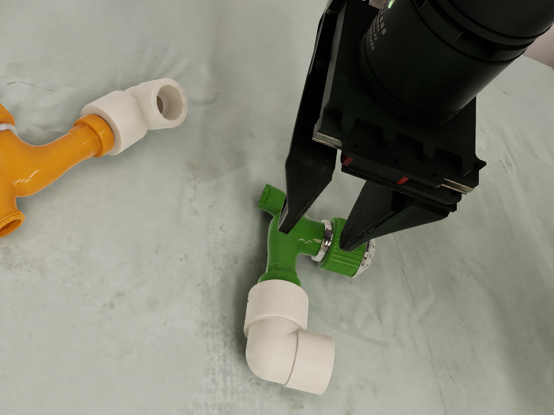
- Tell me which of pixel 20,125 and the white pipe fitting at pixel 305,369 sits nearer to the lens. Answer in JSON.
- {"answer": "white pipe fitting at pixel 305,369"}
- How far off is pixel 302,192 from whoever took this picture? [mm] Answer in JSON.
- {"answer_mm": 274}
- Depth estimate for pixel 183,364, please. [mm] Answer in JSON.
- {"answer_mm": 299}
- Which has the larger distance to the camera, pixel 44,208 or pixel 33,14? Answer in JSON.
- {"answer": "pixel 33,14"}
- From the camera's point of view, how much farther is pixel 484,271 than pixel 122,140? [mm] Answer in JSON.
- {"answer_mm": 123}
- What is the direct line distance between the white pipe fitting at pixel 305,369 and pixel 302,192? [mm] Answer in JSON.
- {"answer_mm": 95}
